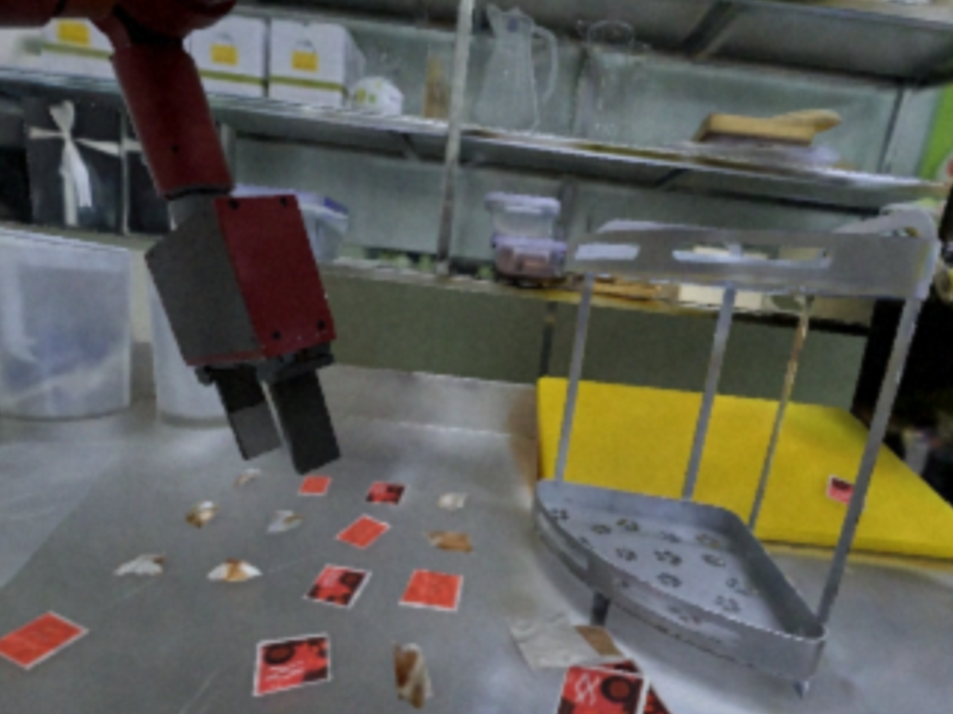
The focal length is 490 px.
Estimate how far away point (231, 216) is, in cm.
24.8
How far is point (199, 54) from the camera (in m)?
0.91
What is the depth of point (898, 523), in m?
0.64
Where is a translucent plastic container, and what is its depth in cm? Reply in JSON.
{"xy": [39, 323], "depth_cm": 70.6}
